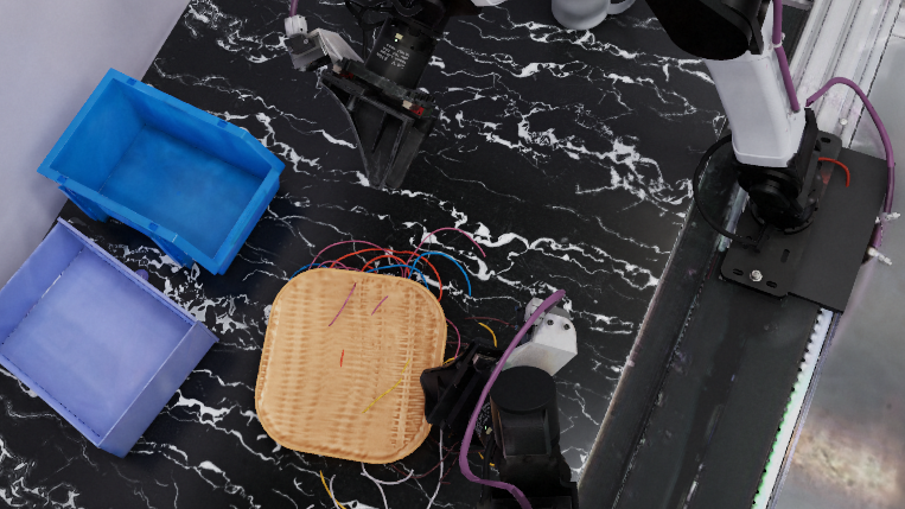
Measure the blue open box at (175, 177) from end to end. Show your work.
Actual size ≈ 24.9 cm
Edge pixels: (71, 121), (257, 222)
Apparent size = √((257 − 71)² + (222 − 121)²) = 212 px
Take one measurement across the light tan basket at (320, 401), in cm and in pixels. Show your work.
Actual size ≈ 19.9 cm
Edge pixels: (335, 456), (366, 273)
Apparent size = √((366 − 335)² + (456 − 273)²) = 186 px
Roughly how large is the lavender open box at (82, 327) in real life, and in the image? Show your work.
Actual size ≈ 23.7 cm
Edge pixels: (15, 271), (169, 398)
Apparent size = √((169 − 15)² + (398 − 271)²) = 200 px
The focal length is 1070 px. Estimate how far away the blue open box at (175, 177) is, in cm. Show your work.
Distance from the camera = focal length × actual size / apparent size = 1070 × 24.9 / 212 = 125.7 cm
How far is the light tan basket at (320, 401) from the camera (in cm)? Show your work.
Distance from the camera = focal length × actual size / apparent size = 1070 × 19.9 / 186 = 114.5 cm
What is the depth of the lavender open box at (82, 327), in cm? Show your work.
Distance from the camera = focal length × actual size / apparent size = 1070 × 23.7 / 200 = 126.8 cm
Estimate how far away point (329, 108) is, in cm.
132.5
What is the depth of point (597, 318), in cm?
114.9
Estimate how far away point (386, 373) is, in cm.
115.6
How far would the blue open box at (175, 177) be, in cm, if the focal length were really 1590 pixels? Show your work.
Distance from the camera = focal length × actual size / apparent size = 1590 × 24.9 / 212 = 186.8 cm
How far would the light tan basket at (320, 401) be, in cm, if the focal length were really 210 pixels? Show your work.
Distance from the camera = focal length × actual size / apparent size = 210 × 19.9 / 186 = 22.5 cm
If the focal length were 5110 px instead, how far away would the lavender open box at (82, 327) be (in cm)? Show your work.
Distance from the camera = focal length × actual size / apparent size = 5110 × 23.7 / 200 = 605.5 cm
